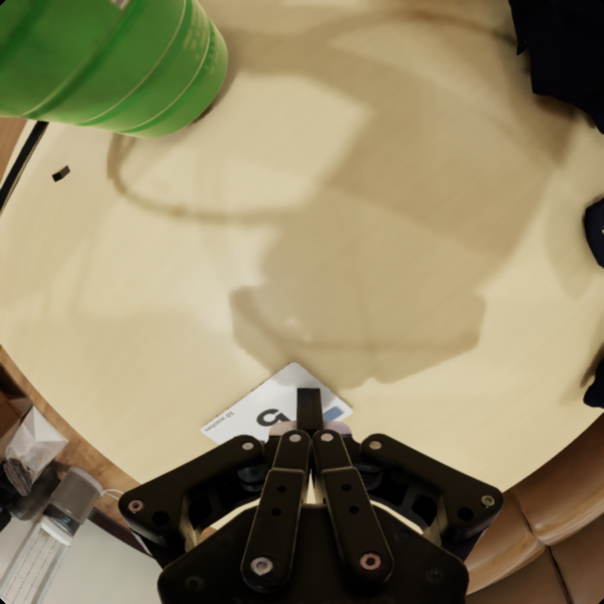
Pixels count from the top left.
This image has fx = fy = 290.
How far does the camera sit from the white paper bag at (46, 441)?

approximately 82.8 centimetres

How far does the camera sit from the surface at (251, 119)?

approximately 10.6 centimetres

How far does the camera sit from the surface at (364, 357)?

approximately 14.3 centimetres

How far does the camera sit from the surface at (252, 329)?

approximately 14.1 centimetres

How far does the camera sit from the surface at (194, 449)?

approximately 17.8 centimetres

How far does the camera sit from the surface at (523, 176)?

approximately 10.5 centimetres

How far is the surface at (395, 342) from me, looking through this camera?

approximately 14.0 centimetres

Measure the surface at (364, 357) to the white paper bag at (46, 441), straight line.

approximately 146.8 centimetres

